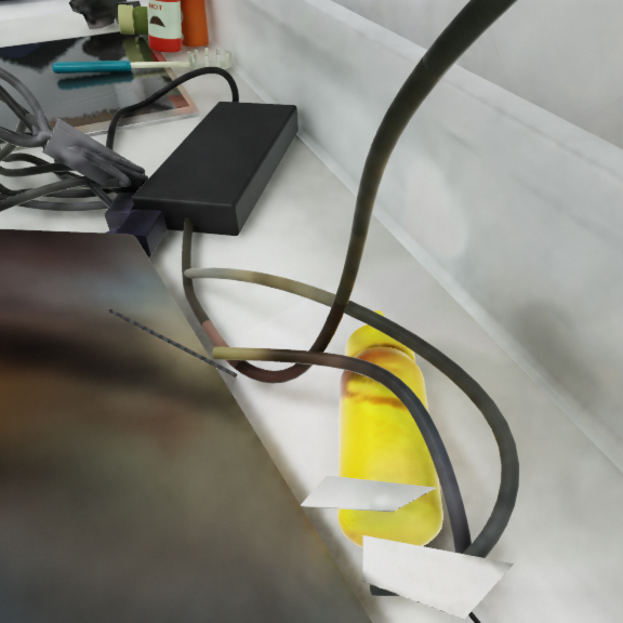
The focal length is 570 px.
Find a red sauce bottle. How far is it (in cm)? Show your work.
Location: (166, 21)
Opposite edges: (148, 26), (180, 25)
Apparent size = sqrt((180 - 148)^2 + (26 - 25)^2) = 32 px
Physical size: about 3.5 cm
Depth = focal length * physical size / apparent size = 570 * 3.5 / 32 = 62.3 cm
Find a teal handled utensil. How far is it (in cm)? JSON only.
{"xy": [107, 67], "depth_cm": 58.1}
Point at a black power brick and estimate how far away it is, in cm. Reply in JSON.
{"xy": [215, 156], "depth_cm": 38.9}
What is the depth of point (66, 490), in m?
0.17
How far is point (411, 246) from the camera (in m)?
0.34
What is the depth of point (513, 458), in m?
0.17
